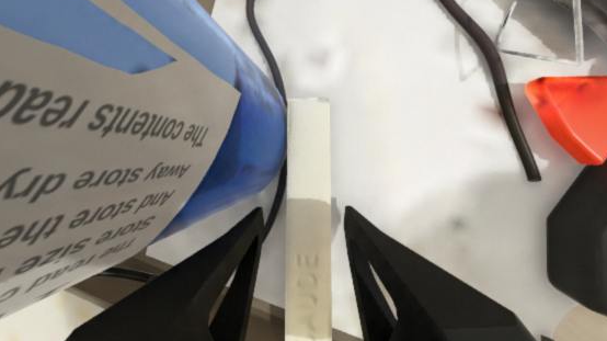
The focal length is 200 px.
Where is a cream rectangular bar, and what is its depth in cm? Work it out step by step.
Pixel: (304, 181)
Opposite edges: (286, 228), (330, 228)
Size in the image = 330 − 286 = 44 px
Actual size ≈ 2.4 cm
Distance from the camera = focal length × actual size ÷ size in the image = 200 × 2.4 ÷ 44 = 10.9 cm
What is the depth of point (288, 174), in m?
0.11
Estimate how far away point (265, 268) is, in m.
0.13
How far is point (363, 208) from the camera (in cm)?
12.4
